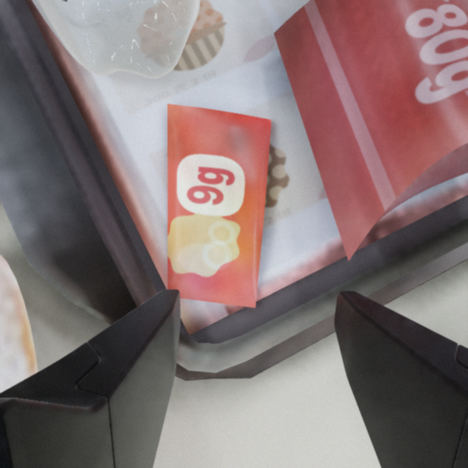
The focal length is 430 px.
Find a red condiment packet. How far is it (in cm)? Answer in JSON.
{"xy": [226, 145], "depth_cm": 18.2}
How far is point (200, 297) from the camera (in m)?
0.178
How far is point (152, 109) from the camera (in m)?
0.193
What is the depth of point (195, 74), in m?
0.196
